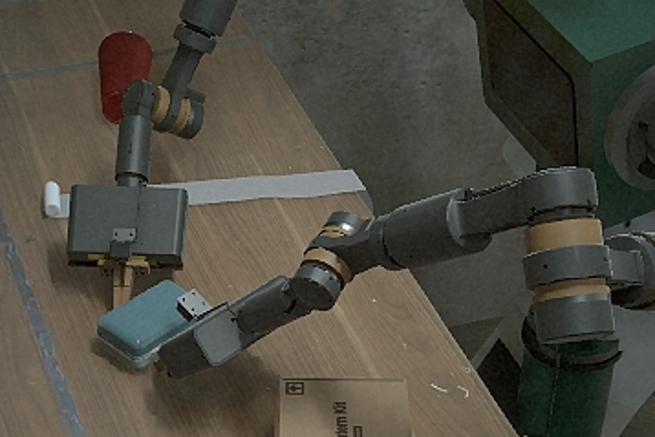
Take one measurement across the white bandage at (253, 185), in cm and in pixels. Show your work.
Actual size ≈ 25.9 cm
Edge pixels: (179, 182), (367, 192)
Size in pixels = √((367 − 179)² + (192 − 182)²) = 188 px
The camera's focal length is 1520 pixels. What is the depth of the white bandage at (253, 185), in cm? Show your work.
Distance from the camera = focal length × actual size ÷ size in pixels = 1520 × 25.9 ÷ 188 = 209.4 cm
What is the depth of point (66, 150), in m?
2.13
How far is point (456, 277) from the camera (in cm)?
313.5
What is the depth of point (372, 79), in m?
2.77
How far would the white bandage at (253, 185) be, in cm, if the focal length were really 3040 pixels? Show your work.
Distance from the camera = focal length × actual size ÷ size in pixels = 3040 × 25.9 ÷ 188 = 418.8 cm
